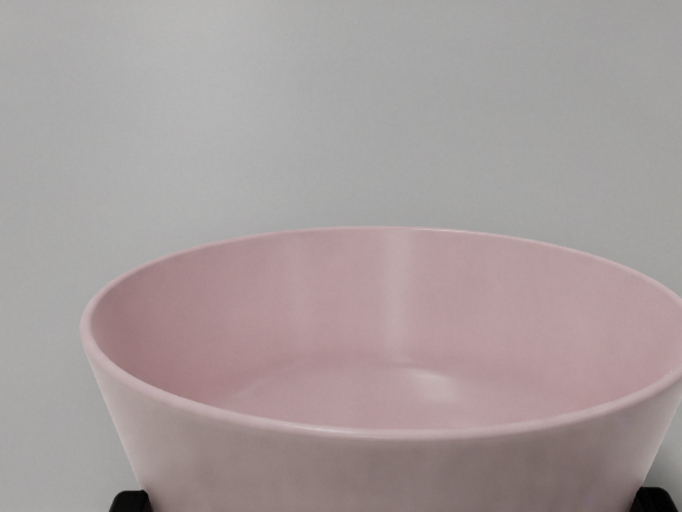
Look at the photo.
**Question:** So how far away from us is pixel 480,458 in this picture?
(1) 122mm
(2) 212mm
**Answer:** 1

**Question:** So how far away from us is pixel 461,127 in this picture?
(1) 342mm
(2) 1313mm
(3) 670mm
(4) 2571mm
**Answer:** 1

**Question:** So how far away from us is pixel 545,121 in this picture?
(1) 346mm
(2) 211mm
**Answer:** 1

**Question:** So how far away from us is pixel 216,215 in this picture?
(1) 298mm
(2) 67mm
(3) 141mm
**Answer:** 1

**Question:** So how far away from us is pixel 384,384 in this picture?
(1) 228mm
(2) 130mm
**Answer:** 1

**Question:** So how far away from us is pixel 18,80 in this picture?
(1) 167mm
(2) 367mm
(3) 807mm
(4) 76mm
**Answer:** 2

